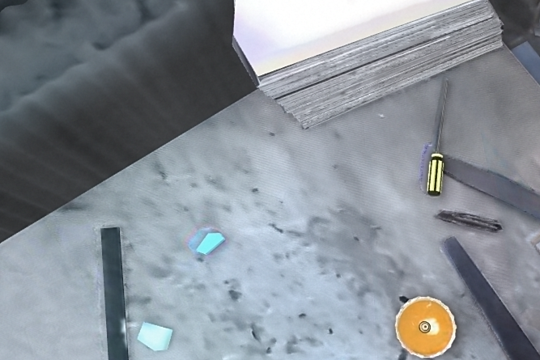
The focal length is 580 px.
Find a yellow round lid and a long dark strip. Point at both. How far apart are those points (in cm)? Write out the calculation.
Yellow round lid: at (418, 318), depth ≈ 101.5 cm
Long dark strip: at (118, 357), depth ≈ 106.2 cm
Difference across the image ≈ 54.3 cm
Depth difference = 106.2 - 101.5 = 4.7 cm
Total distance = sqrt(difference across the image^2 + depth difference^2) = sqrt(54.3^2 + 4.7^2) = 54.5 cm
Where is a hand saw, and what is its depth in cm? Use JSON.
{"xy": [500, 315], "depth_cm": 99.7}
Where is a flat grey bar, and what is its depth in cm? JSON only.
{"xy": [474, 179], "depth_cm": 107.2}
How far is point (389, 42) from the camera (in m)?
1.010
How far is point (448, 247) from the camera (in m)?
1.046
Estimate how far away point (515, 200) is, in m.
1.044
